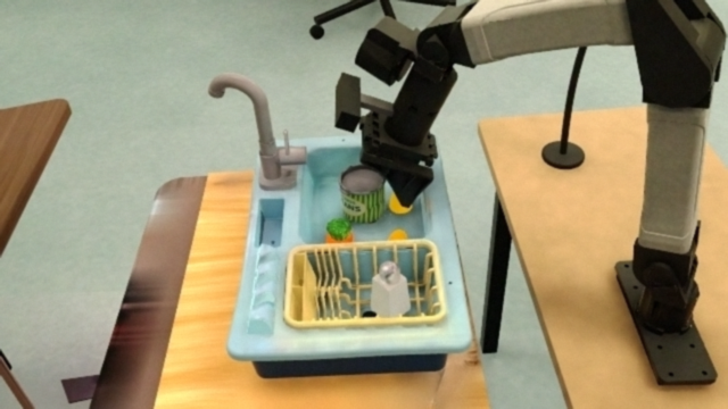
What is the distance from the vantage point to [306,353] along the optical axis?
0.76m

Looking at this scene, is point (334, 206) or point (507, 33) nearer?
point (507, 33)

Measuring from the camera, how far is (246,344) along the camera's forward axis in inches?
30.40

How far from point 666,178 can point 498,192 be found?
412mm

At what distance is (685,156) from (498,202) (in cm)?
63.9

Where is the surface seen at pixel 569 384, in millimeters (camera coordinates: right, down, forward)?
(254, 223, 865)

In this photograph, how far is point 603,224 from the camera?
1073mm

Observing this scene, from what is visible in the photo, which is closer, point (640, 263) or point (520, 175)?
point (640, 263)

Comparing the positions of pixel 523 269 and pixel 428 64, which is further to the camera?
pixel 523 269

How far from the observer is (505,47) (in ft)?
2.48

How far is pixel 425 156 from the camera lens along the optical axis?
90.0 cm

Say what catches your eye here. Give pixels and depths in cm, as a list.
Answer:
- light grey container [393,283]: 81.0 cm
- grey topped can [362,209]: 97.0 cm
- grey faucet spout [259,96]: 88.6 cm
- grey faucet knob [284,159]: 94.6 cm
- yellow dish rack [298,265]: 87.5 cm

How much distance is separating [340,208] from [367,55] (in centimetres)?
25.0

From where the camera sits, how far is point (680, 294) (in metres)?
0.82

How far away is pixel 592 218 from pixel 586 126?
24.7 cm

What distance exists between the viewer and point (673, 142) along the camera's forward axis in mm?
728

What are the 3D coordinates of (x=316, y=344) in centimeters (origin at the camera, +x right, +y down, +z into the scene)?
(-5.2, 15.4, 76.8)

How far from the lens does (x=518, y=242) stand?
3.457 ft
